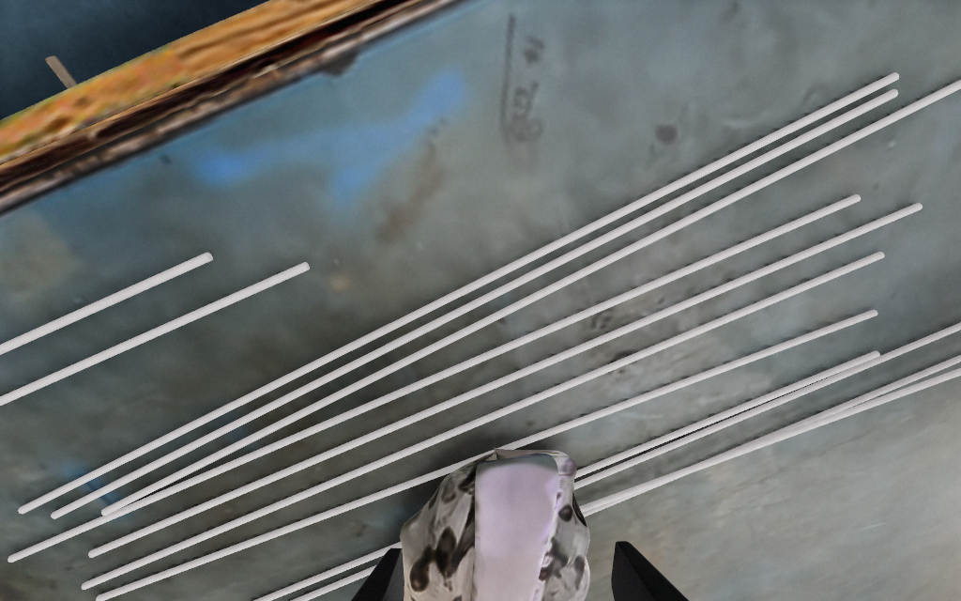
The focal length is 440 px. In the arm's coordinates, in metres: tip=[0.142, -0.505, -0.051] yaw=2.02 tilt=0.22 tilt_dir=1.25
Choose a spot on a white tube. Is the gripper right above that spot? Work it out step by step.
White tube: at (7, 399)
Going straight down, the gripper lands at: (495, 510)
Offset right in the image: about -0.135 m
Offset up in the image: about 0.027 m
Image right, in the arm's axes = (cos(yaw), sin(yaw)) = (cos(2.02), sin(2.02)) = (-0.434, 0.901)
Image up, in the arm's axes = (-sin(yaw), cos(yaw)) = (-0.901, -0.434)
Move = offset right * image right + offset up * image up = -0.135 * (-0.434, 0.901) + 0.027 * (-0.901, -0.434) = (0.034, -0.133) m
Goal = tip + move = (0.142, -0.505) + (0.034, -0.133) = (0.176, -0.638) m
Distance to move = sqrt(0.034^2 + (-0.133)^2) = 0.137 m
Lined up (within 0.02 m)? 0.137 >= 0.02, so no
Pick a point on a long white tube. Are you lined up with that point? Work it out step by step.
Long white tube: at (793, 259)
Going straight down, the gripper lands at: (495, 510)
Offset right in the image: about 0.108 m
Offset up in the image: about 0.053 m
Image right, in the arm's axes = (cos(yaw), sin(yaw)) = (cos(2.02), sin(2.02)) = (-0.434, 0.901)
Image up, in the arm's axes = (-sin(yaw), cos(yaw)) = (-0.901, -0.434)
Move = offset right * image right + offset up * image up = 0.108 * (-0.434, 0.901) + 0.053 * (-0.901, -0.434) = (-0.095, 0.074) m
Goal = tip + move = (0.142, -0.505) + (-0.095, 0.074) = (0.047, -0.431) m
Distance to move = sqrt((-0.095)^2 + 0.074^2) = 0.120 m
Lined up (within 0.02 m)? 0.120 >= 0.02, so no
